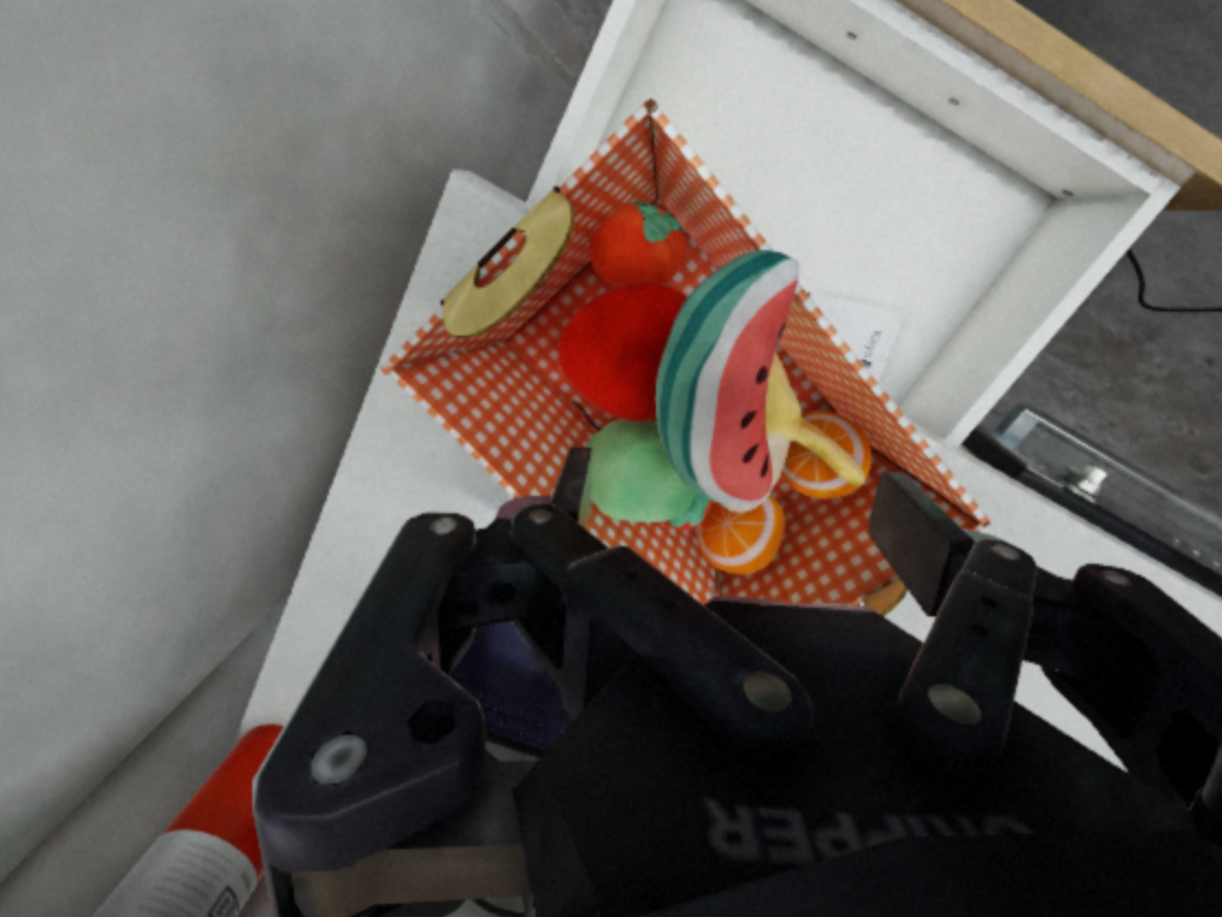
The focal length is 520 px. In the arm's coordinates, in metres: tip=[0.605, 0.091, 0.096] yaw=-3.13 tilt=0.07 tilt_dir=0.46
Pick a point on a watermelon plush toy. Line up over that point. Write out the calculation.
Watermelon plush toy: pixel (705, 382)
Going straight down, the gripper lands at: (716, 410)
Offset right in the picture ≈ -0.006 m
Offset up in the picture ≈ 0.012 m
Picture right, in the arm's axes = (cos(yaw), sin(yaw)) = (cos(-3.13), sin(-3.13)) = (-1.000, -0.012)
Picture up, in the arm's axes = (-sin(yaw), cos(yaw)) = (0.012, -1.000)
Move = offset right · picture right + offset up · picture up = -0.006 · (-1.000, -0.012) + 0.012 · (0.012, -1.000) = (0.006, -0.012) m
Target = tip + move = (0.605, 0.091) + (0.006, -0.012) = (0.611, 0.079) m
Length of the move = √(0.006² + (-0.012)²) = 0.013 m
Lined up before moving (within 0.02 m)? 0.013 < 0.02, so yes
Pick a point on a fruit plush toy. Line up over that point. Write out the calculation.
Fruit plush toy: pixel (637, 251)
Going straight down, the gripper lands at: (716, 410)
Offset right in the picture ≈ -0.043 m
Offset up in the picture ≈ 0.056 m
Picture right, in the arm's axes = (cos(yaw), sin(yaw)) = (cos(-3.13), sin(-3.13)) = (-1.000, -0.012)
Picture up, in the arm's axes = (-sin(yaw), cos(yaw)) = (0.012, -1.000)
Move = offset right · picture right + offset up · picture up = -0.043 · (-1.000, -0.012) + 0.056 · (0.012, -1.000) = (0.044, -0.055) m
Target = tip + move = (0.605, 0.091) + (0.044, -0.055) = (0.649, 0.036) m
Length of the move = √(0.044² + (-0.055)²) = 0.070 m
Lined up before moving (within 0.02 m)? 0.070 ≥ 0.02, so no
